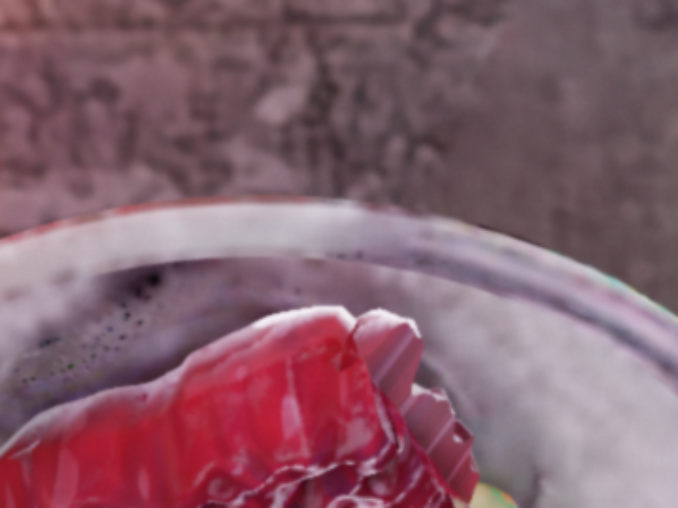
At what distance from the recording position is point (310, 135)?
39.8 centimetres

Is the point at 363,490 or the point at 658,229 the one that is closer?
the point at 363,490

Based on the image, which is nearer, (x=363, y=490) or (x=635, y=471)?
(x=363, y=490)

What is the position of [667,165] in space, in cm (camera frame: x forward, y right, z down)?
(41.2, 10.4, -2.9)

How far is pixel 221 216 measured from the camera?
30.9 centimetres

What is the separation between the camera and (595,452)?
462 mm

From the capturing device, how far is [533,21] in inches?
14.98

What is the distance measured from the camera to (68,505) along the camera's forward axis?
405 millimetres

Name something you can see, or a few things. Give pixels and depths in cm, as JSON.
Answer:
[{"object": "dark red crinkled slab", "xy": [170, 474], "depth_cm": 38.5}]

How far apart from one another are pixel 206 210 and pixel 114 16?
0.308 feet

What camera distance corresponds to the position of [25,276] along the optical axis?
318 millimetres

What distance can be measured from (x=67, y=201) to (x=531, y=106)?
0.151m

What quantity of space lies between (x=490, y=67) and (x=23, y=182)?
0.500ft

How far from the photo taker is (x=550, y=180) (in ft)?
1.354

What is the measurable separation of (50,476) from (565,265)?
7.48 inches

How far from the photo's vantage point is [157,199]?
40.9 centimetres

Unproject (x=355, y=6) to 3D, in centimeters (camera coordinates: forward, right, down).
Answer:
(37.4, 0.5, -7.4)
